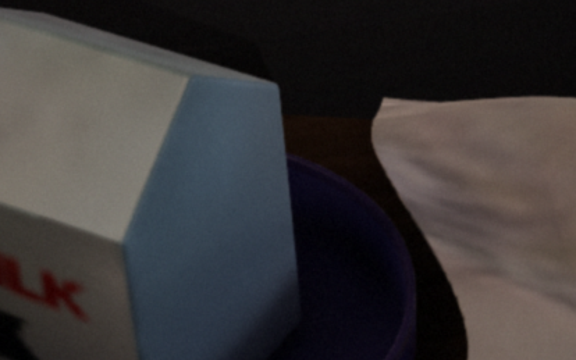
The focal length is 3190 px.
Query: how far between point x=483, y=225 and the container at x=103, y=154
(Unit: inches) Roughly is fine. Say it as you would aloud.
Result: four inches
Query: Which is nearer to the camera, would you say: the container at x=103, y=154 or point x=258, y=42?
Result: the container at x=103, y=154
Query: How far is it from point x=419, y=207 over to point x=416, y=4 in inches? Roughly is fine. Say it as you would aloud.
Result: thirty-eight inches
Query: What depth would a depth sensor at the camera report for point x=416, y=4 in inches? Roughly is fine. Say it as you would aloud.
Result: sixty-one inches
